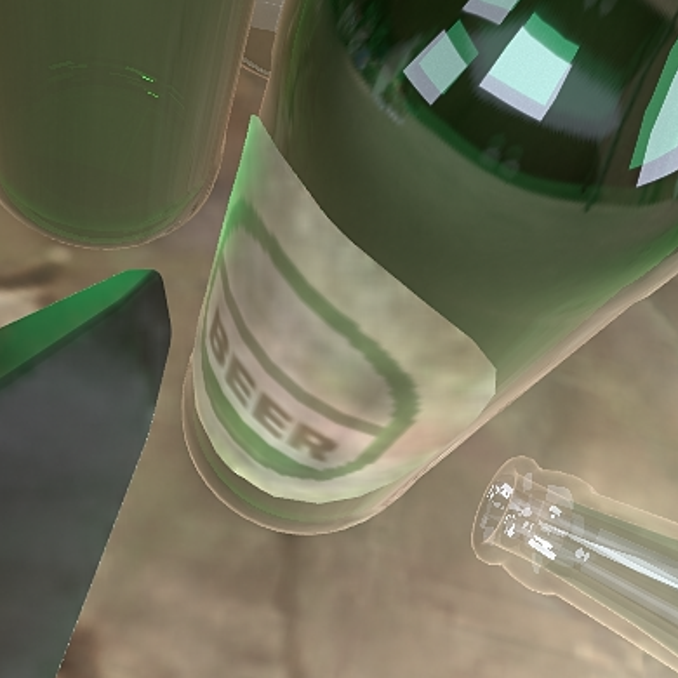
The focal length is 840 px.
To line the hand up with point [677, 489], how far left or right, and how far up or down?
right by 71 millimetres; down by 122 millimetres
Say whether the arm needs to shift left or right to align with point [645, 465].
right
in my own camera frame should I move up or down so I'm pointing straight at point [645, 465]
down
What's the camera depth reading for point [645, 465]?
258 millimetres
